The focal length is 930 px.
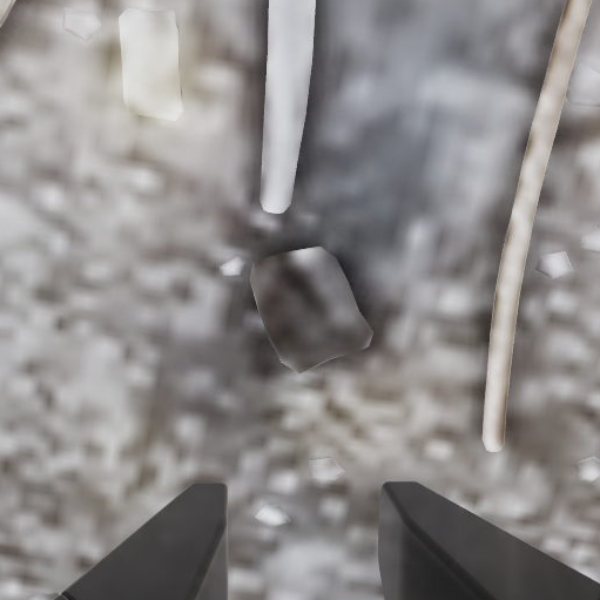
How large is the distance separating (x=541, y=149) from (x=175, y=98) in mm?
52

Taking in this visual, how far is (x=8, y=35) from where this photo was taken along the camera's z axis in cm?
12.6

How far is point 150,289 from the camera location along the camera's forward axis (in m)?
0.14

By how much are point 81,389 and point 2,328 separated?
15mm

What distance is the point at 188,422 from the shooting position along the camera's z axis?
0.482 feet

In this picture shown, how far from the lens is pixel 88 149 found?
0.13 meters

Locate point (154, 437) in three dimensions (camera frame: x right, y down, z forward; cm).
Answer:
(-2.3, 2.2, 14.7)

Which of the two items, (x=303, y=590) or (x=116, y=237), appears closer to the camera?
(x=116, y=237)

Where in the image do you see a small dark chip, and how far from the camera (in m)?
[305,317], 0.133 m

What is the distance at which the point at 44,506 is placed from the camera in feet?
0.49

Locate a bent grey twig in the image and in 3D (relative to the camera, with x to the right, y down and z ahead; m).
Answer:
(288,96), at (-0.002, -0.028, 0.126)

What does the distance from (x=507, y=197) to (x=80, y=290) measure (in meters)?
0.07

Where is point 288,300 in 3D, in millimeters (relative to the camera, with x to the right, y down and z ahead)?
(-2, 0, 132)

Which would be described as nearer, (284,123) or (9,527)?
(284,123)

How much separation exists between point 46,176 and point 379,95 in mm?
50

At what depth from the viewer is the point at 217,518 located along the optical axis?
0.09 metres

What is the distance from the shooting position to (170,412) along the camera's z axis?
0.15 metres

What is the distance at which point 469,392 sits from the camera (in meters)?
0.15

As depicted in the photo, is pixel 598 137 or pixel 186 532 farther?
pixel 598 137
